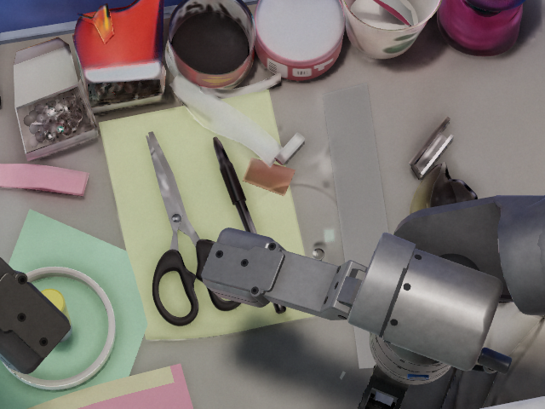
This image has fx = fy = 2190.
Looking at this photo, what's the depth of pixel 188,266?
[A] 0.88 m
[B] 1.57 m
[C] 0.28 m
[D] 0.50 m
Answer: B
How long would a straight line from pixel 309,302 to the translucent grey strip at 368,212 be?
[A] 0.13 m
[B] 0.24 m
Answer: B
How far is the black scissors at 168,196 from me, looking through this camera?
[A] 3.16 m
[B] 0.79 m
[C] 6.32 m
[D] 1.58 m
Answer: D
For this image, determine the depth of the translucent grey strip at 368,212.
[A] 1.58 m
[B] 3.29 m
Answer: A
